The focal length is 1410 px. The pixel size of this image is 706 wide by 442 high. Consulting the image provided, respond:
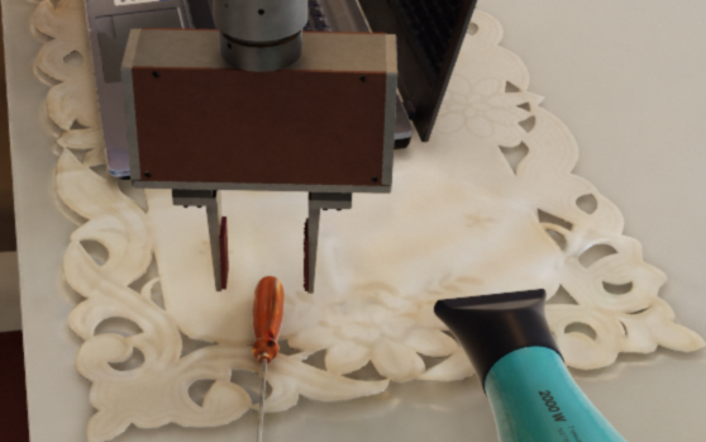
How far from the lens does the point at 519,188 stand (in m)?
1.02

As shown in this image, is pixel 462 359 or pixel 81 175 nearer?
pixel 462 359

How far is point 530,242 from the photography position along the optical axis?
97.1 cm

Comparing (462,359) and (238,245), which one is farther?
(238,245)

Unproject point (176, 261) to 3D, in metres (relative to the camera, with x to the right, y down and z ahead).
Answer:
(-0.119, 0.027, 0.946)

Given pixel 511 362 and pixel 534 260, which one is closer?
pixel 511 362

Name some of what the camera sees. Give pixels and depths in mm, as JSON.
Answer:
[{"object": "teal hair dryer", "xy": [518, 399], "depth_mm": 765}, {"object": "orange handled screwdriver", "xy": [263, 300], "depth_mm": 889}]

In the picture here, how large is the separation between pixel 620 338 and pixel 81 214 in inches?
14.98

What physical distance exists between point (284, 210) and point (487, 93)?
223 mm

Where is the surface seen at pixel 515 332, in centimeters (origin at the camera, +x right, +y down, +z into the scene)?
(9.2, 6.3, 80.2)

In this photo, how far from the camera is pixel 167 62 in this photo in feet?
2.54

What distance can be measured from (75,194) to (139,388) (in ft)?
0.68

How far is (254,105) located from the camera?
78.4 centimetres

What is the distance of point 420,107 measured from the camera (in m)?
1.06

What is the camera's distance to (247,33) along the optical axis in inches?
29.59

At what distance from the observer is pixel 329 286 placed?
0.93 metres

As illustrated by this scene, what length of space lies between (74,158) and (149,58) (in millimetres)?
284

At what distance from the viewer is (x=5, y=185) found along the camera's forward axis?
149.9 cm
